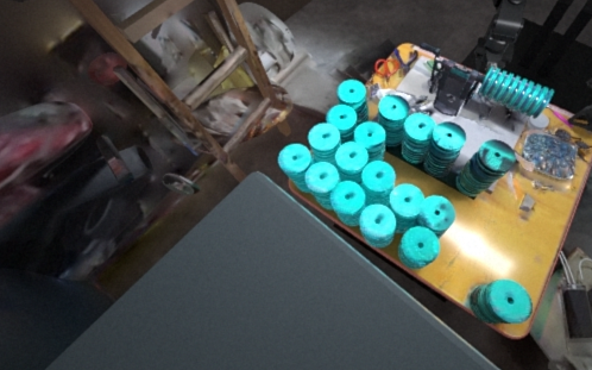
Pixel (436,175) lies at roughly 0.77m from the camera.
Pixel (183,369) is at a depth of 0.42m.
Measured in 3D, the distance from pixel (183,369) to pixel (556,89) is 1.71m.
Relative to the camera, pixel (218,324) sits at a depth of 0.43m.
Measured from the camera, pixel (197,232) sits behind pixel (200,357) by 0.06m.
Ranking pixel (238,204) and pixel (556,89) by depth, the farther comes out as pixel (556,89).
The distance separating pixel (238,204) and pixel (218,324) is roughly 0.16m.
